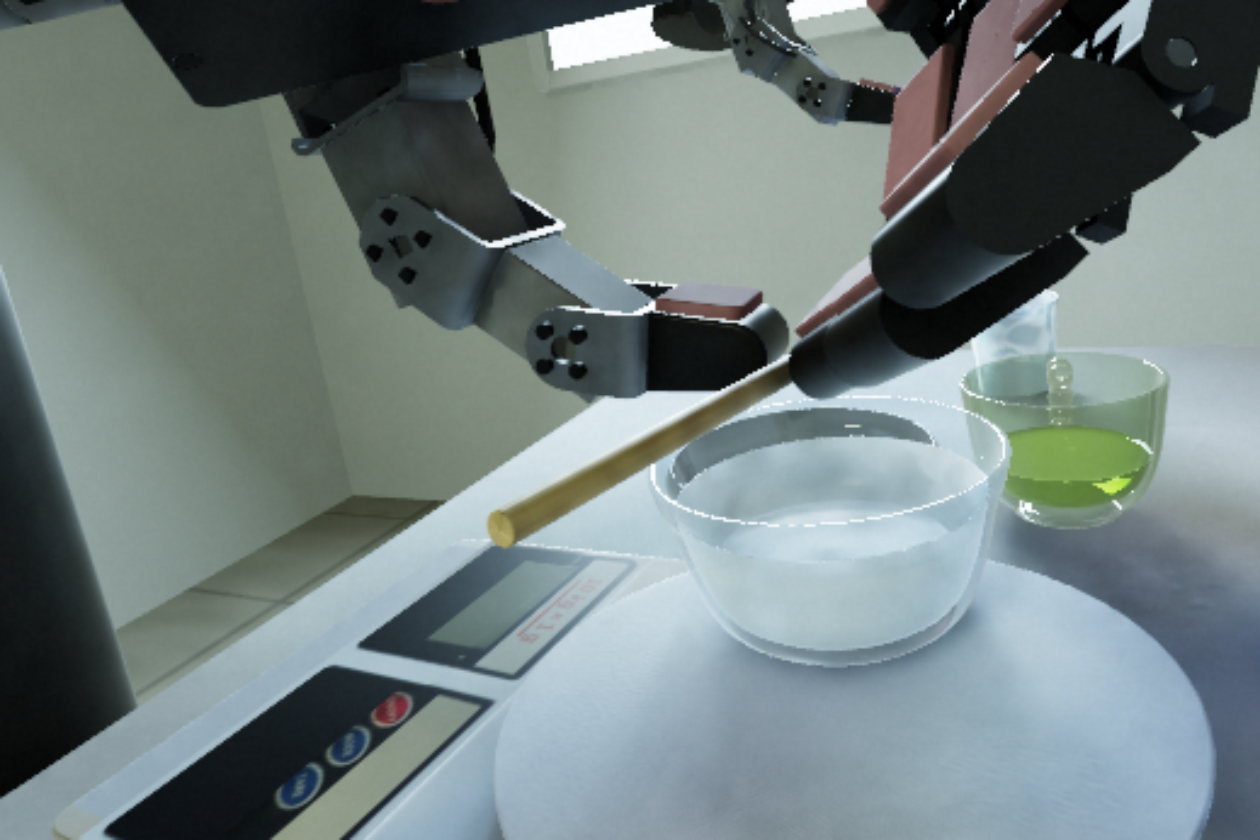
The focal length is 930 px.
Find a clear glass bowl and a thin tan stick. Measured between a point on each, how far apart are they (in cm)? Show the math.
Clear glass bowl: at (843, 583), depth ≈ 18.5 cm
Thin tan stick: at (540, 511), depth ≈ 13.5 cm
Gap in the image plane ≈ 6.0 cm
Depth gap = 18.5 - 13.5 = 5.0 cm
Total distance = √(gap in the image plane² + depth gap²) = √(6.0² + 5.0²) = 7.8 cm
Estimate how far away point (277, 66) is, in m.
0.190
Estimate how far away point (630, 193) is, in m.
2.092
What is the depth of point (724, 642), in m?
0.217
